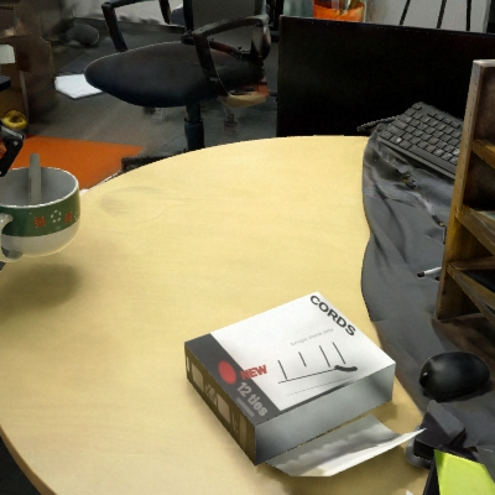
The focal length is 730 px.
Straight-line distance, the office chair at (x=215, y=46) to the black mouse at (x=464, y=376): 210.8 centimeters.
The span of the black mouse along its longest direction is 8.5 centimeters.
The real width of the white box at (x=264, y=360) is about 19.3 centimeters.
